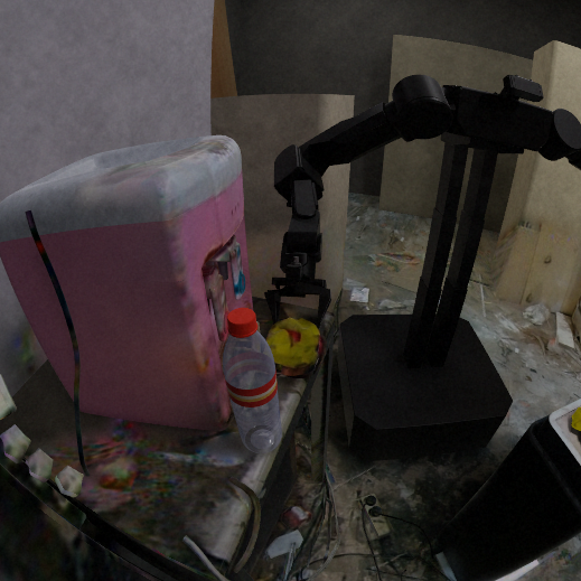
- the empty plastic bottle at 258,408/the white topped black cabinet at 527,483 closer to camera: empty plastic bottle
- distance from camera to the yellow bag at 294,357 (centimeters): 57
- depth reading for pixel 535,93 (centimeters): 52
